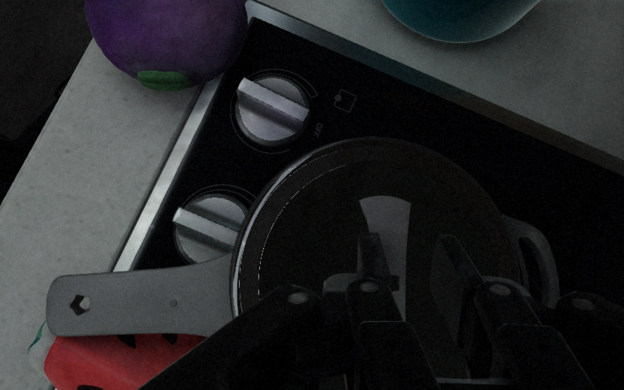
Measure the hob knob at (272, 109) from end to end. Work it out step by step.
Real size ~ 4.1 cm
Edge pixels: (272, 75), (272, 147)
Size in pixels = 147 - 75 = 72 px
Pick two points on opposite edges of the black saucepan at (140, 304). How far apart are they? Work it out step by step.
Real size ~ 2.5 cm
Edge pixels: (136, 269), (145, 333)
Size in pixels = sqrt((145 - 136)**2 + (333 - 269)**2) = 65 px
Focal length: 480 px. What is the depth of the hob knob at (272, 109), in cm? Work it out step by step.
Distance from the camera = focal length * real size / size in pixels = 480 * 4.1 / 72 = 27.3 cm
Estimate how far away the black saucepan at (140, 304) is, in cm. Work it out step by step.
Distance from the camera = focal length * real size / size in pixels = 480 * 2.5 / 65 = 18.5 cm
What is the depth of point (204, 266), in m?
0.190
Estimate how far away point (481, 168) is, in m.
0.284
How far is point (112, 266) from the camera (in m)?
0.256
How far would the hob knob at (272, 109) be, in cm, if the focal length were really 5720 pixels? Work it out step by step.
Distance from the camera = focal length * real size / size in pixels = 5720 * 4.1 / 72 = 325.7 cm
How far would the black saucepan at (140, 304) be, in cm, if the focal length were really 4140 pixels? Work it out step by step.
Distance from the camera = focal length * real size / size in pixels = 4140 * 2.5 / 65 = 159.2 cm
